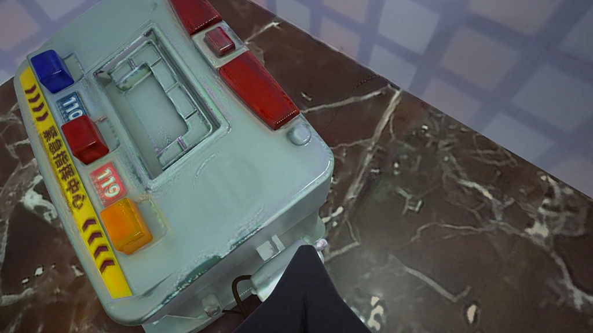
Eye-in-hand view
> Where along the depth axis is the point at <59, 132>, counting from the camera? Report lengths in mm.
228 mm.
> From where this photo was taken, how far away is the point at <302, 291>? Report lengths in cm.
7.4 cm.
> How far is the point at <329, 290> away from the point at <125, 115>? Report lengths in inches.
8.8 in.
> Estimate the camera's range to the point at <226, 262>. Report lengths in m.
0.194 m.
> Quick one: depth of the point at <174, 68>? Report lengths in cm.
23.8 cm.
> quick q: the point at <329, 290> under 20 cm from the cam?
Yes.
